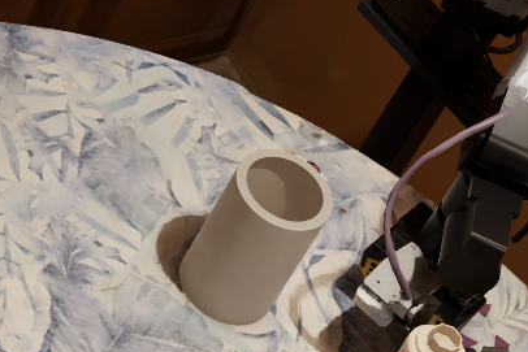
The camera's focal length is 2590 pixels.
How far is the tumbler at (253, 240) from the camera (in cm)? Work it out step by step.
Physical span ≈ 17.7 cm
Edges: (208, 316), (304, 157)
Span in pixels = √((304 − 208)² + (316 − 157)²) = 186 px
Distance from the camera = focal length × physical span / span in pixels = 2590 × 17.7 / 186 = 246.5 cm
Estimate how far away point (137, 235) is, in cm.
248.0
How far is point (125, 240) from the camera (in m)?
2.471
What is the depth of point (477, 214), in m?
2.318
